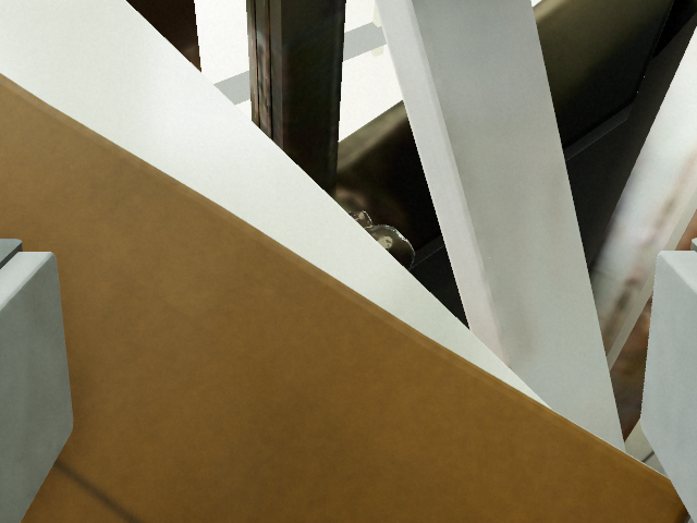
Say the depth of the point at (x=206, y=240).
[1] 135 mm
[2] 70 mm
[1] 135 mm
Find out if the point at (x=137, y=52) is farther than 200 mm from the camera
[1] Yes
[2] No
[1] Yes
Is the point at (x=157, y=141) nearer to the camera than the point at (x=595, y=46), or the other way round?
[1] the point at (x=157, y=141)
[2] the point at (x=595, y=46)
[1] the point at (x=157, y=141)
